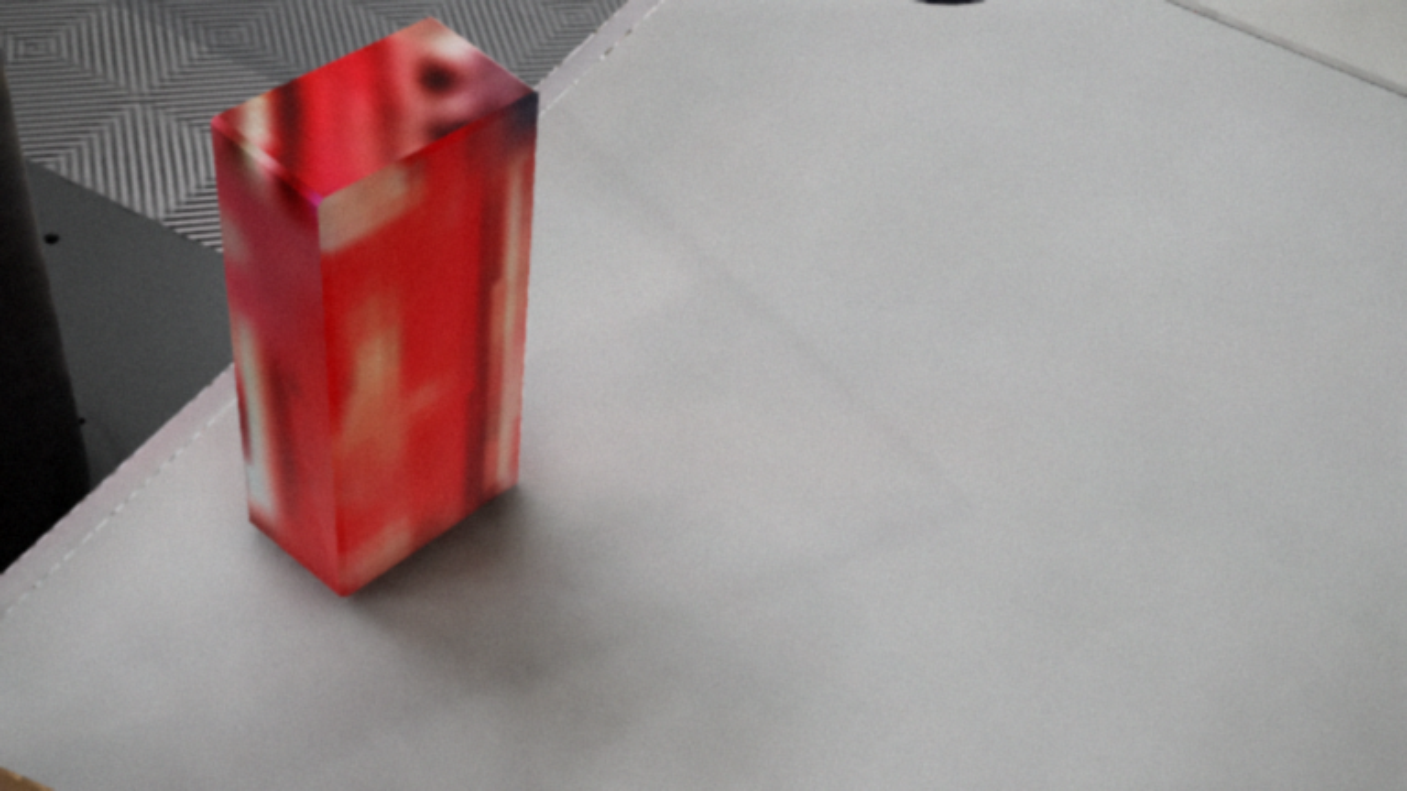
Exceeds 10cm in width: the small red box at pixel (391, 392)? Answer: Nope
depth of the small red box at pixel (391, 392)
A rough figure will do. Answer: Roughly 26cm
